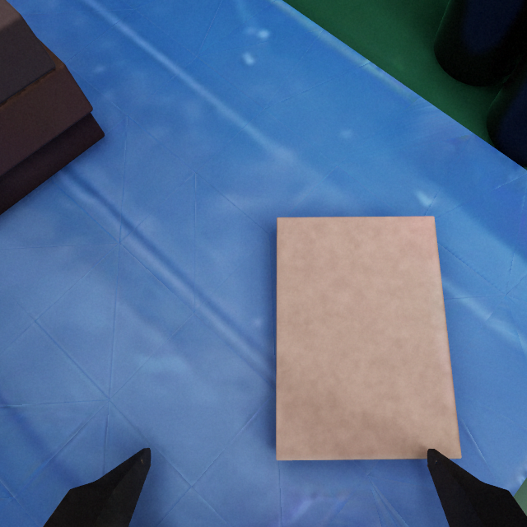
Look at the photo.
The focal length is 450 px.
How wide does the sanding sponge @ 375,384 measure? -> Just about 6.7 cm.
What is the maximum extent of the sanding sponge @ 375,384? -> 9.4 cm, roughly.
